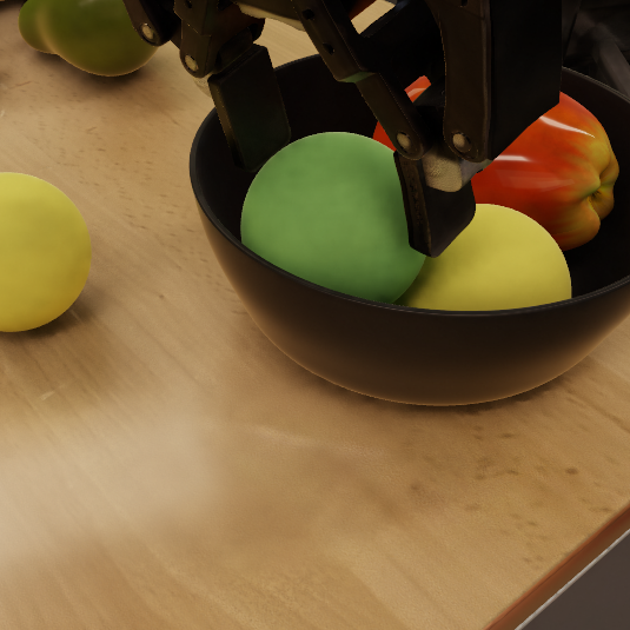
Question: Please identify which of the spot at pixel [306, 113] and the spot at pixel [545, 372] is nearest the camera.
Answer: the spot at pixel [545, 372]

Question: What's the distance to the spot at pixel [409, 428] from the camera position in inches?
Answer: about 12.3 inches

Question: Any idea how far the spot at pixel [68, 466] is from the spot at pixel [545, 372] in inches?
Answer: about 6.2 inches

